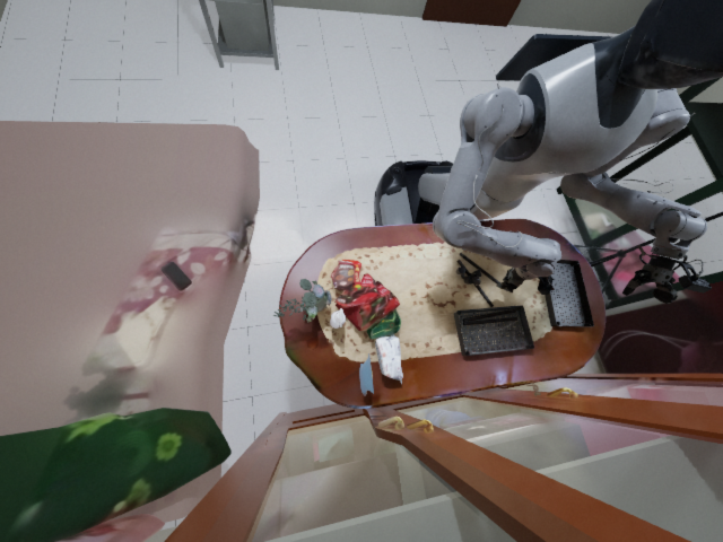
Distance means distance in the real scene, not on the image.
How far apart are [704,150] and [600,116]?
1.41 meters

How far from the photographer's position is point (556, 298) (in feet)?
4.13

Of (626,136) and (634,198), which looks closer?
(626,136)

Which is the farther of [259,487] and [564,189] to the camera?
[564,189]

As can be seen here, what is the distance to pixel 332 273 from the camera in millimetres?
1115

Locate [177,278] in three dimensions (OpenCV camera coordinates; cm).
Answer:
(-89.7, 3.6, 147.8)

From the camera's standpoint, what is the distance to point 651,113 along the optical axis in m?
0.74

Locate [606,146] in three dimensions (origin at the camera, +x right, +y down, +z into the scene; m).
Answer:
(0.598, -0.305, 0.740)

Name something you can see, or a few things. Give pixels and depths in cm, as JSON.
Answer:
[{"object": "white packet", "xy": [384, 346], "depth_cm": 103.4}, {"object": "dark rectangular block", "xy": [180, 279], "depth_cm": 147.8}, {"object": "vase", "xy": [312, 300], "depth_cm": 91.6}, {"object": "black tray", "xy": [569, 267], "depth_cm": 131.8}, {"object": "red packets", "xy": [364, 316], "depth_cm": 104.7}]

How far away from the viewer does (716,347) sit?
1.36 m

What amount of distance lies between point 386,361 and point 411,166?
51.56 inches

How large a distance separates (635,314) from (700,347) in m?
0.30

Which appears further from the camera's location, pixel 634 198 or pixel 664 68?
pixel 634 198

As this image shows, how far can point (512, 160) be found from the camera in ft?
2.90

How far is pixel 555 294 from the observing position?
126.5 centimetres

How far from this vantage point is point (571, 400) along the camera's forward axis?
2.536 feet

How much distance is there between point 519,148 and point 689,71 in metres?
0.33

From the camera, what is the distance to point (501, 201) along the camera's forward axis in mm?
1105
